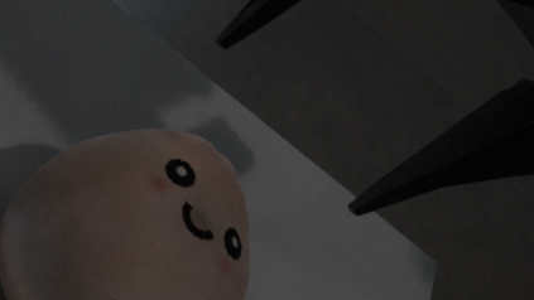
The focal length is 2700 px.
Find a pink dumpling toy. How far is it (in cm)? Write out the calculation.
Pixel: (123, 219)
Endpoints: (1, 284), (249, 243)
Size in pixels = sqrt((249 - 1)^2 + (284 - 243)^2) = 251 px
True size: about 8.7 cm
Distance from the camera = focal length * true size / size in pixels = 2700 * 8.7 / 251 = 93.6 cm
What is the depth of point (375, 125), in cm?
237.4
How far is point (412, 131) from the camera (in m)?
2.406
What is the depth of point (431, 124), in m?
2.429
